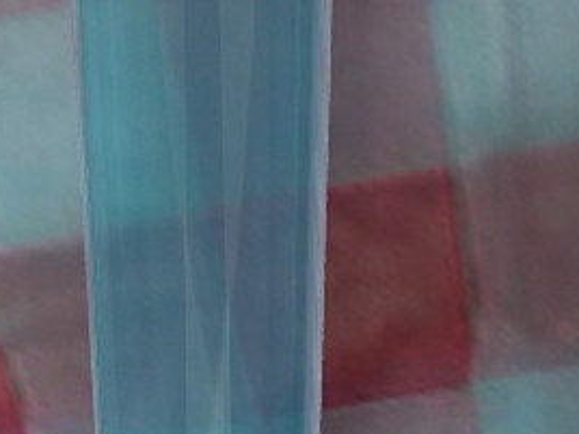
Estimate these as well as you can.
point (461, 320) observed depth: 7.3 inches
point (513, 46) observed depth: 6.7 inches
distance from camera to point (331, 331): 7.3 inches
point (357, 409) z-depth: 7.5 inches
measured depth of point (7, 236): 7.1 inches
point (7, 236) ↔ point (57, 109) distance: 0.7 inches
